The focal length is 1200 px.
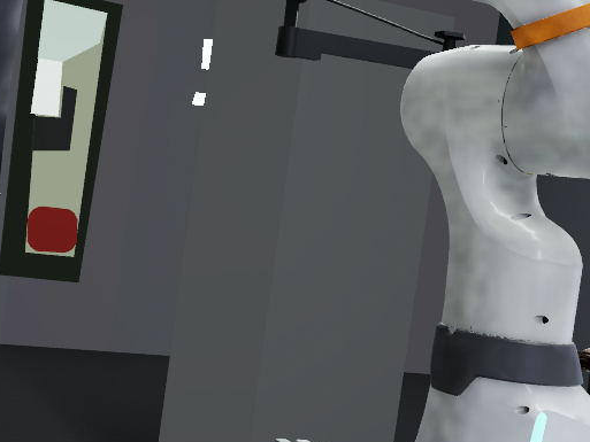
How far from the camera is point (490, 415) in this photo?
1.00 meters

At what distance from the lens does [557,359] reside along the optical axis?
3.301ft

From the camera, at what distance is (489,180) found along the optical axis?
1.03 meters

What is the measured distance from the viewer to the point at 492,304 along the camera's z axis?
100.2 centimetres

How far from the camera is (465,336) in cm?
101.0

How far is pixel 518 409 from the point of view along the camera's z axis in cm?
99.3
